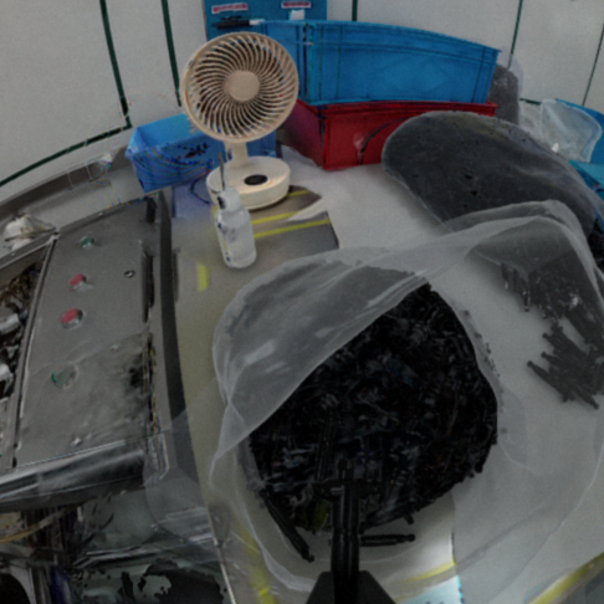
**Question:** What's the distance to the beige desk fan seen at column 242, row 87 from the camera position?
(A) 29.2 cm
(B) 16.1 cm
**Answer:** A

**Question:** Alignment to the translucent squeeze bottle seen at column 241, row 230, two components please: lateral and vertical.
(A) left: 8.5 cm and up: 15.1 cm
(B) left: 8.5 cm and down: 15.1 cm
(C) right: 8.5 cm and up: 15.1 cm
(D) right: 8.5 cm and down: 15.1 cm
**Answer:** A

**Question:** My fingers vs the beige desk fan seen at column 242, row 87: how far apart, left to right?
(A) right: 9.0 cm
(B) left: 9.0 cm
**Answer:** B

**Question:** How far away along the pointing direction is the translucent squeeze bottle seen at column 241, row 230 from the gripper fingertips?
(A) 25.3 cm
(B) 45.0 cm
**Answer:** A

